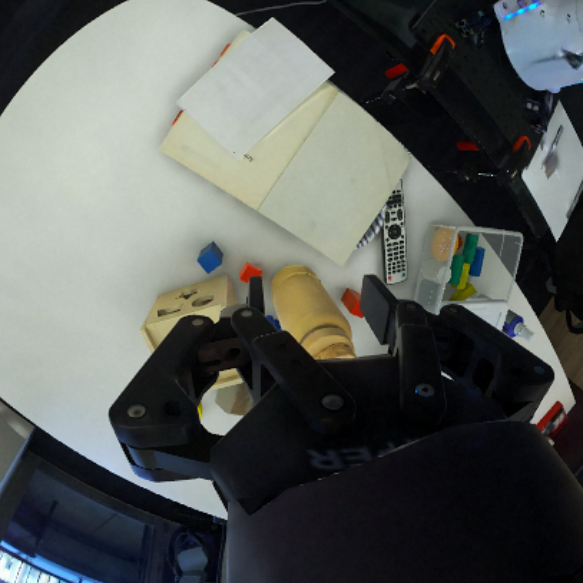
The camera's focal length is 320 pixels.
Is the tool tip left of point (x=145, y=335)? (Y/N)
N
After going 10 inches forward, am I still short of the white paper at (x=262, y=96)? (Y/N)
Y
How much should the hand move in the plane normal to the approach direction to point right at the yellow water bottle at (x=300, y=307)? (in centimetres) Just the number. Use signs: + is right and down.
(3.1, 13.7)
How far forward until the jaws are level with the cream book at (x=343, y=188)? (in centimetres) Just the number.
35.7
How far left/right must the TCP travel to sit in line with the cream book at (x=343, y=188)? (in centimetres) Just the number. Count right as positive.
11.6
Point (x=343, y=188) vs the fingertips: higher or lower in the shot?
higher
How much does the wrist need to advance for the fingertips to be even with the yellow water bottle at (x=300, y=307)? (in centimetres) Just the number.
22.6
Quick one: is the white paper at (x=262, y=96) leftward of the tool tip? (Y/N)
Y
